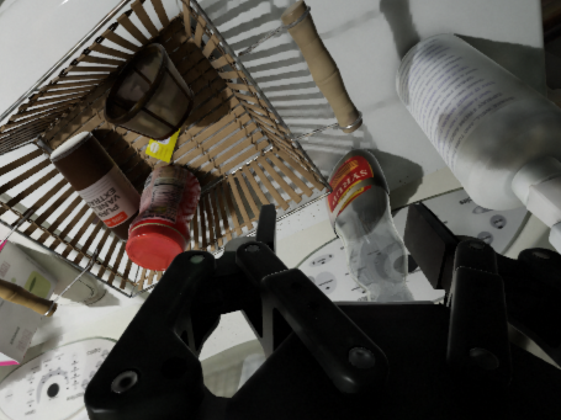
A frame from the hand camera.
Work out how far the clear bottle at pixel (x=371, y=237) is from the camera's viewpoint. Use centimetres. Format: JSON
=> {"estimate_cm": 36.5}
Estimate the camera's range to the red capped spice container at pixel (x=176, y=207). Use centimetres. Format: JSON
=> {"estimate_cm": 41.2}
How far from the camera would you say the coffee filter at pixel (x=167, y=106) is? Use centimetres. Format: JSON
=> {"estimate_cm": 34.0}
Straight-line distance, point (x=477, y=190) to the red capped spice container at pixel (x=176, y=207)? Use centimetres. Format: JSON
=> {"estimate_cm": 30.8}
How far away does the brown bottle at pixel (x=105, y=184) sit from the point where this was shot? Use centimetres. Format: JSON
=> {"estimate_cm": 41.3}
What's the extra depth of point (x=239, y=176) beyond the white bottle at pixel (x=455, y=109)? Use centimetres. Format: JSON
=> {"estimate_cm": 18.1}
